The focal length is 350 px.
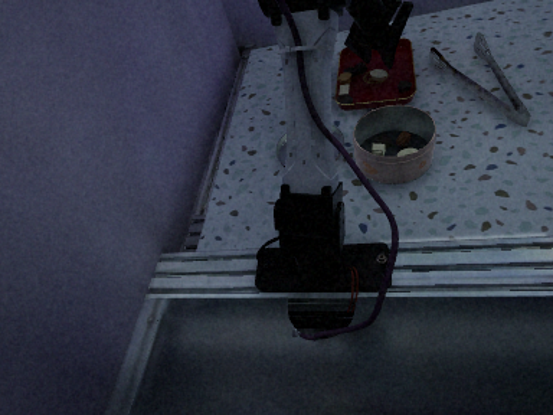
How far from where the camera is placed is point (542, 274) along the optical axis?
1.480 ft

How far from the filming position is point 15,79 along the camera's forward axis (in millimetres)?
384

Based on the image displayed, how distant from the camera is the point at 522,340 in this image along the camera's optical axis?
409 millimetres

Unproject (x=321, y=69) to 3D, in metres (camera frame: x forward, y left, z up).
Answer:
(0.369, -0.048, 0.147)

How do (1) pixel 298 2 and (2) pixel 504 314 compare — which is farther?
(2) pixel 504 314

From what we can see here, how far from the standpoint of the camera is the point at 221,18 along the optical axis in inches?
37.87

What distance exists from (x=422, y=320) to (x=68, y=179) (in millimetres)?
493

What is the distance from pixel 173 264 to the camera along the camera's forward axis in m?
0.610

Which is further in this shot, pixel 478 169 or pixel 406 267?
pixel 478 169

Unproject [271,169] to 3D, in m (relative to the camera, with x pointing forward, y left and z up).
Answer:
(0.700, 0.010, 0.077)

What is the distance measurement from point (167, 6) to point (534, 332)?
81.5 centimetres

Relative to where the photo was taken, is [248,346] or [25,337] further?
[248,346]

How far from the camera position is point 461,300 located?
0.453m

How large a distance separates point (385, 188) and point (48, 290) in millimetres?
515

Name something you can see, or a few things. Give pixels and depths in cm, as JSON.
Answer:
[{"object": "pink round tin", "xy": [406, 117], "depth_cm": 63.9}]

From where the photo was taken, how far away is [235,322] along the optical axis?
0.512m

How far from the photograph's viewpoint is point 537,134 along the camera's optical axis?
0.591 m

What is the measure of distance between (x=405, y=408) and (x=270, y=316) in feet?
0.666
